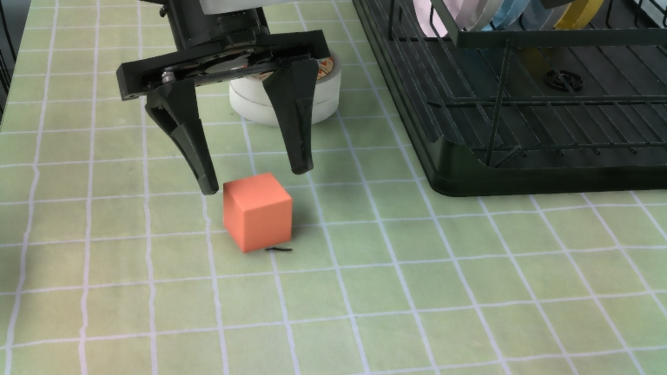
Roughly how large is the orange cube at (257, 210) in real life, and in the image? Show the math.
True size ≈ 4.8 cm
Edge pixels: (249, 177), (266, 247)
Size in pixels = √((266 - 249)² + (247 - 177)²) = 72 px
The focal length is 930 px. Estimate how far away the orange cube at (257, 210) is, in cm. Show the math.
Distance from the camera = focal length × true size / size in pixels = 930 × 4.8 / 72 = 62.0 cm
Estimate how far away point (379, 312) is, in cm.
56.8
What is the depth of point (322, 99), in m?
0.746
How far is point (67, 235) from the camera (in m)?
0.615
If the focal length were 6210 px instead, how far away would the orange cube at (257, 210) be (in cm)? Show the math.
Distance from the camera = focal length × true size / size in pixels = 6210 × 4.8 / 72 = 414.0 cm
